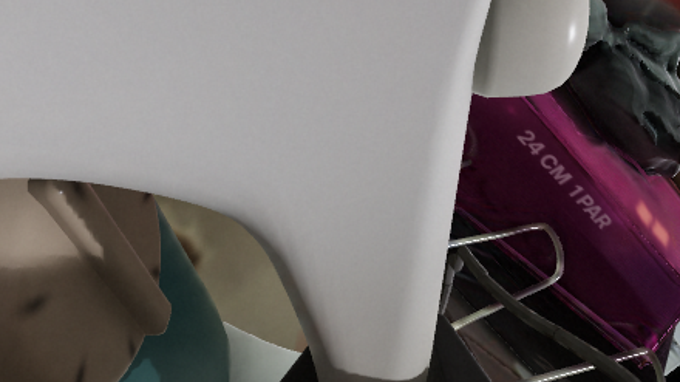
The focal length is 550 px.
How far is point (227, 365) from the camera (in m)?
0.145
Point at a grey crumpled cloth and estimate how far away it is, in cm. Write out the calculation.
Pixel: (614, 65)
Endpoints: (618, 148), (665, 31)
Apparent span = sqrt((665 - 618)**2 + (148 - 31)**2) = 126 px
Actual span ~ 9.0 cm
Distance = focal length * actual span / apparent span = 550 * 9.0 / 126 = 39.3 cm
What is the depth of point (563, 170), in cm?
39.1
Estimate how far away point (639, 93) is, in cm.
38.1
